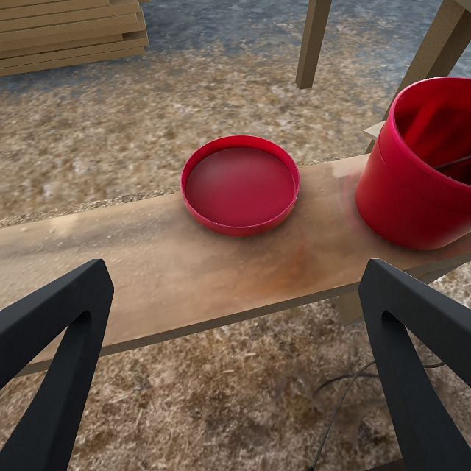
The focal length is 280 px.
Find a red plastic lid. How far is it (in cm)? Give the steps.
Pixel: (244, 185)
Endpoints: (180, 185), (299, 185)
Span in the image = 299 − 180 = 119 px
Actual span ≈ 12.2 cm
Distance from the camera = focal length × actual span / span in the image = 280 × 12.2 / 119 = 28.7 cm
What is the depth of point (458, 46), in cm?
67.1
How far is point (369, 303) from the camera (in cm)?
8.4
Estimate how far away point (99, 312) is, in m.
0.08
